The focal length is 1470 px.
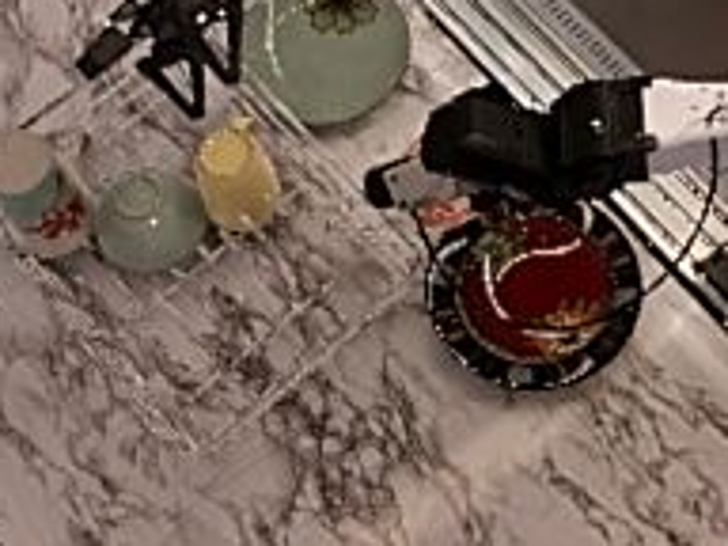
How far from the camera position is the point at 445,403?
1510mm

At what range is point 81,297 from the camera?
62.61 inches

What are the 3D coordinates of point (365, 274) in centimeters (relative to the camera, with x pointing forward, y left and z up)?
(157.0, -0.3, -0.1)

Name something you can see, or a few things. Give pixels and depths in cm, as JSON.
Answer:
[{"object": "black rimmed plate", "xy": [494, 369], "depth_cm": 149.2}, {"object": "yellow mug", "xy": [244, 161], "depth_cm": 148.6}, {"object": "tall mug", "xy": [24, 164], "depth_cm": 146.7}]

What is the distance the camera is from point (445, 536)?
1.460 meters

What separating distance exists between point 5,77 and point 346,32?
1.308 ft

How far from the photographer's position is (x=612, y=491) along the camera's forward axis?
1.462 metres

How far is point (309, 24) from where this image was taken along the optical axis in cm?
168.5

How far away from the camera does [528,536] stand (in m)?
1.453

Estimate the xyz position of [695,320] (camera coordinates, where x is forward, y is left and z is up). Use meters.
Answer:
(1.519, -0.344, -0.048)

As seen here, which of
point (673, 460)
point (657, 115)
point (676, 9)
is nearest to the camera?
point (657, 115)

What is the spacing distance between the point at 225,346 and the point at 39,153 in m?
0.278

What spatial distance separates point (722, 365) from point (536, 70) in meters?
0.400

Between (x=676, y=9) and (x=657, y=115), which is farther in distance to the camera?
(x=676, y=9)

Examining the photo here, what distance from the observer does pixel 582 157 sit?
3.622 feet

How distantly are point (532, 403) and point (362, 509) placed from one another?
7.96 inches

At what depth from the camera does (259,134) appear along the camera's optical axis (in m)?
1.645

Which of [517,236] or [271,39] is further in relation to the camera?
[271,39]
